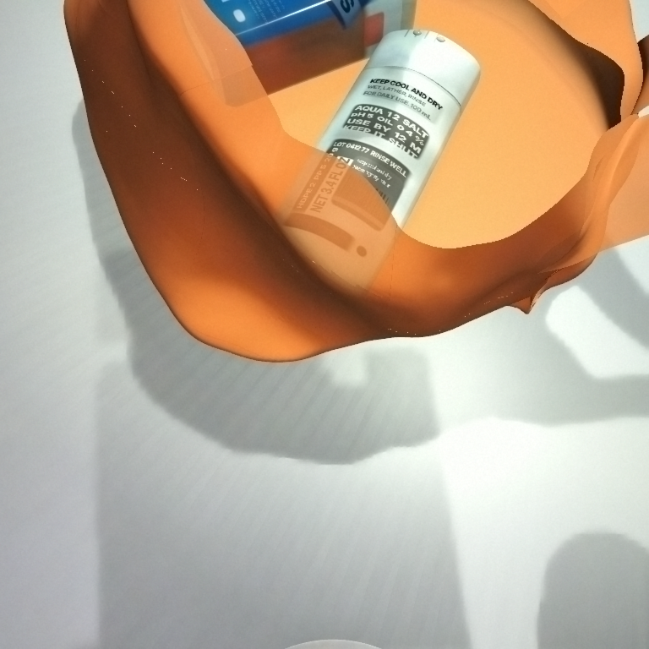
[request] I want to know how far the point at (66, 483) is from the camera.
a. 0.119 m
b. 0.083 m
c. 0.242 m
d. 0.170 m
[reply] c. 0.242 m
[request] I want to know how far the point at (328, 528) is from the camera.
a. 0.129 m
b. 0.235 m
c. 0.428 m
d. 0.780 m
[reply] b. 0.235 m
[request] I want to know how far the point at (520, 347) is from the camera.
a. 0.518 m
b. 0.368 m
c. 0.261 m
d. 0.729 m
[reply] c. 0.261 m
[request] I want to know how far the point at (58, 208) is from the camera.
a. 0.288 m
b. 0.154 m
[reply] a. 0.288 m
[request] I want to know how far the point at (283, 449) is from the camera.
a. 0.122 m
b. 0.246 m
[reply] b. 0.246 m
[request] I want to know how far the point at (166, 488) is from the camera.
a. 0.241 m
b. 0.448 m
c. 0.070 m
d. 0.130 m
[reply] a. 0.241 m
